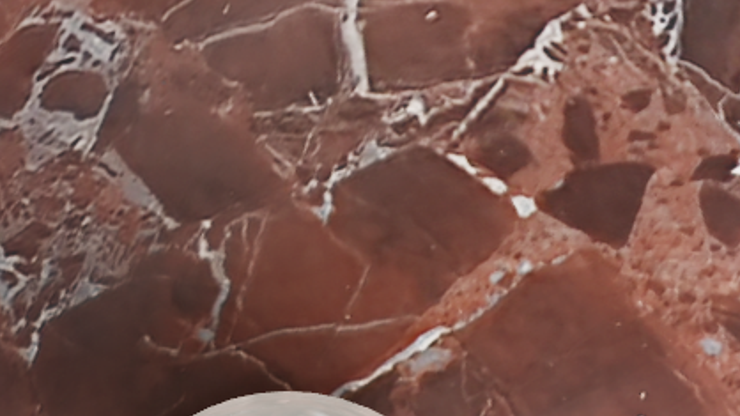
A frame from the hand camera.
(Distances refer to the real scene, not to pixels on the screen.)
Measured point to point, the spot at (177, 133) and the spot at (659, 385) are 14.5 centimetres apart.
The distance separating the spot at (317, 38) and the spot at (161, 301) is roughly 8.9 centimetres.
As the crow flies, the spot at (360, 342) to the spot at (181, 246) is 5.5 centimetres.
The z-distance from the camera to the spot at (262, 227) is 18.7 centimetres.
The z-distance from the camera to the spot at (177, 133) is 19.0 centimetres.
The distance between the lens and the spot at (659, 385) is 18.9 centimetres.
